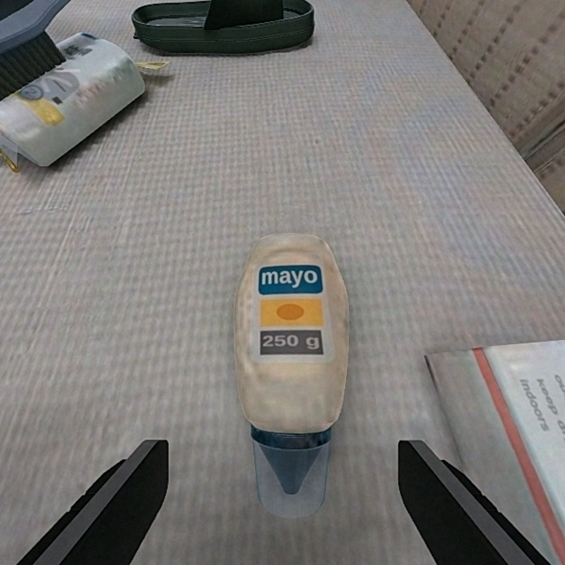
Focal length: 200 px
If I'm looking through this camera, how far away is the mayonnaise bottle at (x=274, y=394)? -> Close to 103 mm.
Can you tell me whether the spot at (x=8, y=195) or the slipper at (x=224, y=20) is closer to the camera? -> The spot at (x=8, y=195) is the nearer one.
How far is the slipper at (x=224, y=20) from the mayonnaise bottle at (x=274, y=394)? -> roughly 470 mm
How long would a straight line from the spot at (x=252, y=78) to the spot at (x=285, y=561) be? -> Around 486 mm.
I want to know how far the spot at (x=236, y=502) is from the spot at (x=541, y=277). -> About 284 mm apart.
